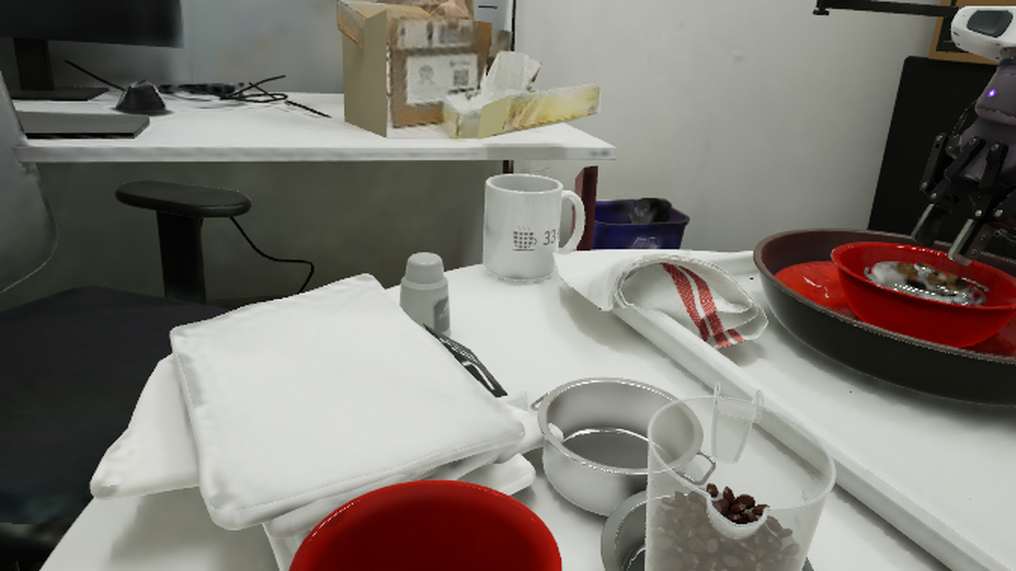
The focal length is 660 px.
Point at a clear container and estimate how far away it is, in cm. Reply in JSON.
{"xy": [690, 456], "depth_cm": 34.6}
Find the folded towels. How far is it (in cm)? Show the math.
Location: (340, 373)
Endpoints: (196, 443), (460, 363)
Apparent span = √((460 − 196)² + (443 − 363)²) = 276 px
Physical span ≈ 14.4 cm
Depth = focal length × physical span ÷ apparent span = 660 × 14.4 ÷ 276 = 34.4 cm
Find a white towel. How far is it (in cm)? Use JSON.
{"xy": [642, 280], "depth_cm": 58.4}
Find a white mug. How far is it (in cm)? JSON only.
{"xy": [529, 243], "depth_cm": 68.4}
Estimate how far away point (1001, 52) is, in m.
0.586
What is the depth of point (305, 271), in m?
2.106
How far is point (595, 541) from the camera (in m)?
0.357
